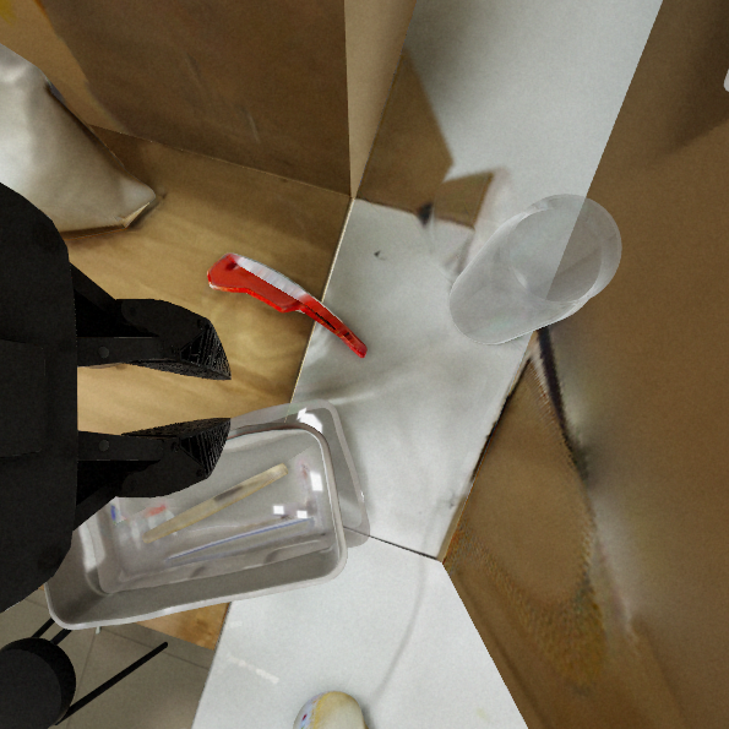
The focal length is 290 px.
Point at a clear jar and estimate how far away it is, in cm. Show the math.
Pixel: (506, 282)
Edge pixels: (503, 223), (563, 318)
Apparent size = sqrt((563 - 503)^2 + (318 - 223)^2) = 112 px
True size ≈ 7.4 cm
Depth = focal length * true size / apparent size = 290 * 7.4 / 112 = 19.2 cm
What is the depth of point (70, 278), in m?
0.06
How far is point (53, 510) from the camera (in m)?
0.06
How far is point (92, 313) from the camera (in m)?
0.09
